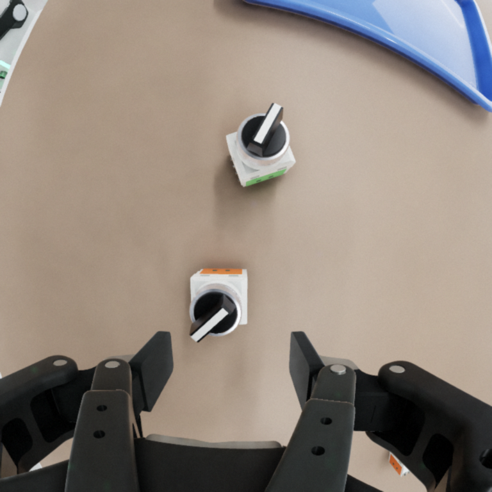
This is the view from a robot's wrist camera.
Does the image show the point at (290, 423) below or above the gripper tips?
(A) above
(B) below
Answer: B
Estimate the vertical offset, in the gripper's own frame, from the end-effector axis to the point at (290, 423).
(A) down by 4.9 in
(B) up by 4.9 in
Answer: A
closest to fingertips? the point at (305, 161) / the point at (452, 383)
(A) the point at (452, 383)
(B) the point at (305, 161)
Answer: B
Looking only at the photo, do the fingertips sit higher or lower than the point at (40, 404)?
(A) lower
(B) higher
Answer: B
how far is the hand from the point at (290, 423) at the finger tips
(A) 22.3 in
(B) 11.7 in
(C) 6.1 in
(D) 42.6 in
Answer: C
